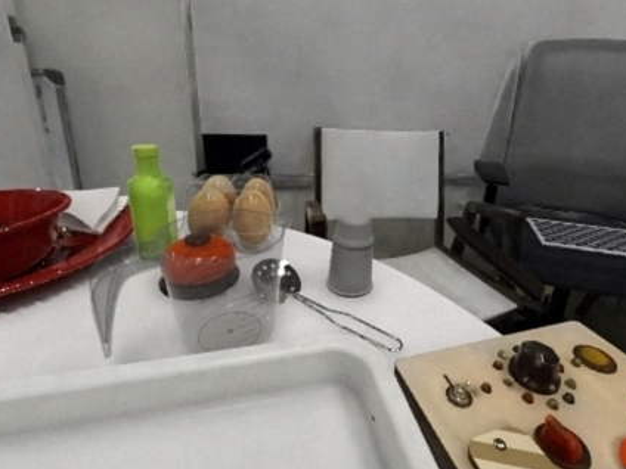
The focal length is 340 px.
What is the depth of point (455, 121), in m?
1.26
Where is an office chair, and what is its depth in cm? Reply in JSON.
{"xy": [589, 92], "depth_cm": 117.6}
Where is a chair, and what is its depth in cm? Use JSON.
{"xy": [383, 185], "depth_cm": 118.2}
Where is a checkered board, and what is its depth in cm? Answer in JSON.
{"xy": [552, 230], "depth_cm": 106.9}
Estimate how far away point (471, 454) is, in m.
0.15
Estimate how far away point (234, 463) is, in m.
0.17
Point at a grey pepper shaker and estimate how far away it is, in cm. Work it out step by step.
Position in the image: (355, 266)
Endpoints: (349, 212), (349, 297)
Span in pixels = 297 − 212 = 85 px
Real span ≈ 7.7 cm
Depth = focal length × real span / span in pixels = 340 × 7.7 / 85 = 30.8 cm
